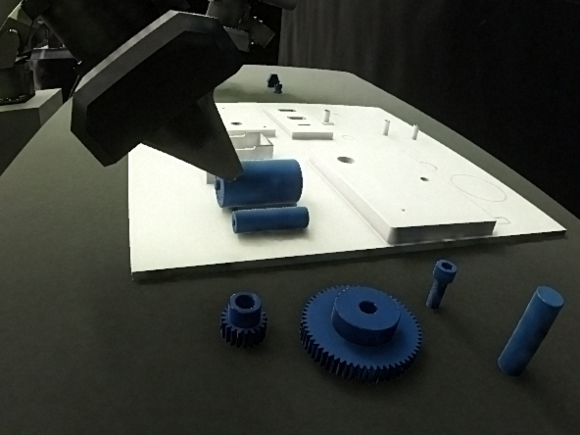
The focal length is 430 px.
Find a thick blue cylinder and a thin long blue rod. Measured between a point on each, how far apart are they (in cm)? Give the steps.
Thick blue cylinder: pixel (285, 189), depth ≈ 29.8 cm
Thin long blue rod: pixel (259, 219), depth ≈ 27.1 cm
Gap in the image plane ≈ 3.1 cm
Depth gap = 29.8 − 27.1 = 2.7 cm
Distance = √(gap in the image plane² + depth gap²) = √(3.1² + 2.7²) = 4.1 cm
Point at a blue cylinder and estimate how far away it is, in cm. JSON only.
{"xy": [524, 333], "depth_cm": 18.0}
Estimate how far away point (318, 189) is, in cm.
34.4
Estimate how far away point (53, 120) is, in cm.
49.8
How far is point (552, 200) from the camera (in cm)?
41.1
